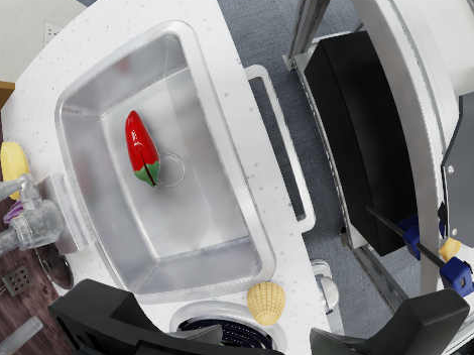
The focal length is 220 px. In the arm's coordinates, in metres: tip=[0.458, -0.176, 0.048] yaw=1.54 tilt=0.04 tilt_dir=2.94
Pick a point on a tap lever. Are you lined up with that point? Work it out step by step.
Tap lever: at (25, 191)
Going straight down, the gripper lands at: (266, 312)
Gap right in the image ≈ -0.237 m
Gap up in the image ≈ 0.088 m
Image right, in the arm's axes = (cos(yaw), sin(yaw)) = (cos(1.54), sin(1.54)) = (0.031, 1.000)
Image up, in the arm's axes = (-sin(yaw), cos(yaw)) = (-1.000, 0.031)
Move = gap right × image right + gap up × image up = -0.237 × (0.031, 1.000) + 0.088 × (-1.000, 0.031) = (-0.095, -0.234) m
Target = tip + move = (0.458, -0.176) + (-0.095, -0.234) = (0.363, -0.410) m
Distance to move = √((-0.095)² + (-0.234)²) = 0.253 m
Lined up (within 0.02 m)? 0.253 ≥ 0.02, so no
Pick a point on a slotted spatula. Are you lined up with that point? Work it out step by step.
Slotted spatula: at (27, 273)
Going straight down, the gripper lands at: (266, 312)
Gap right in the image ≈ -0.314 m
Gap up in the image ≈ -0.034 m (as if seen from straight overhead; perspective puts the point's pixel above the landing spot)
Image right, in the arm's axes = (cos(yaw), sin(yaw)) = (cos(1.54), sin(1.54)) = (0.031, 1.000)
Image up, in the arm's axes = (-sin(yaw), cos(yaw)) = (-1.000, 0.031)
Move = gap right × image right + gap up × image up = -0.314 × (0.031, 1.000) + (-0.034) × (-1.000, 0.031) = (0.024, -0.315) m
Target = tip + move = (0.458, -0.176) + (0.024, -0.315) = (0.482, -0.491) m
Distance to move = √(0.024² + (-0.315)²) = 0.316 m
Lined up (within 0.02 m)? 0.316 ≥ 0.02, so no
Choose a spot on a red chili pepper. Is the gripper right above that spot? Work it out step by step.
Red chili pepper: at (138, 132)
Going straight down, the gripper lands at: (266, 312)
Gap right in the image ≈ -0.135 m
Gap up in the image ≈ 0.138 m
Image right, in the arm's axes = (cos(yaw), sin(yaw)) = (cos(1.54), sin(1.54)) = (0.031, 1.000)
Image up, in the arm's axes = (-sin(yaw), cos(yaw)) = (-1.000, 0.031)
Move = gap right × image right + gap up × image up = -0.135 × (0.031, 1.000) + 0.138 × (-1.000, 0.031) = (-0.142, -0.131) m
Target = tip + move = (0.458, -0.176) + (-0.142, -0.131) = (0.316, -0.307) m
Distance to move = √((-0.142)² + (-0.131)²) = 0.193 m
Lined up (within 0.02 m)? 0.193 ≥ 0.02, so no
